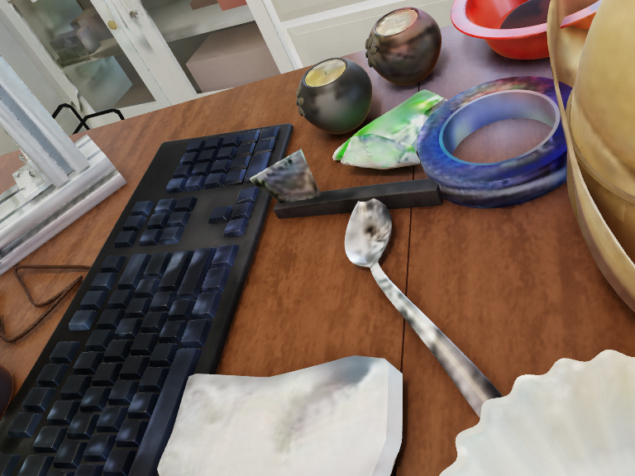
Q1. How far into the scene is the metal spoon at column 375, row 229, counting from the camera? Use a full sentence.
A1. Measured from the camera, the metal spoon at column 375, row 229 is 42.4 cm away.

Q2. If you stretched a string from the blue tape roll at column 490, row 190 straight to the dark round candle holder at column 424, row 41, how long would it be? Use a full sentence.
A2. The 3D distance between the blue tape roll at column 490, row 190 and the dark round candle holder at column 424, row 41 comes to 17.9 cm.

Q3. How far is the spot at pixel column 74, row 361 from where the picture was taken? Use a full sentence.
A3. The spot at pixel column 74, row 361 sits 42.5 cm from the camera.

Q4. What's the length of the vector from the small thin square at column 289, row 175 to the metal spoon at column 375, row 229? Use a full sentence.
A4. The Euclidean distance from the small thin square at column 289, row 175 to the metal spoon at column 375, row 229 measures 7.8 cm.

Q5. How far from the camera would you say the blue tape roll at column 490, row 190 is? Use a full sentence.
A5. The blue tape roll at column 490, row 190 appears at a camera distance of 38.7 cm.

Q6. depth of the aluminium frame stand at column 40, row 194
Use a full sentence.
A6. In camera coordinates, the aluminium frame stand at column 40, row 194 has a depth of 60.7 cm.

Q7. Where along the depth axis is the small thin square at column 289, row 175, counting from the camera? Use a full sentence.
A7. The distance from the camera to the small thin square at column 289, row 175 is 45.1 cm.

Q8. Determine the distance from the aluminium frame stand at column 40, row 194 to the spot at pixel column 520, row 297. Use a full sentence.
A8. Between the aluminium frame stand at column 40, row 194 and the spot at pixel column 520, row 297, the distance is 47.9 cm.

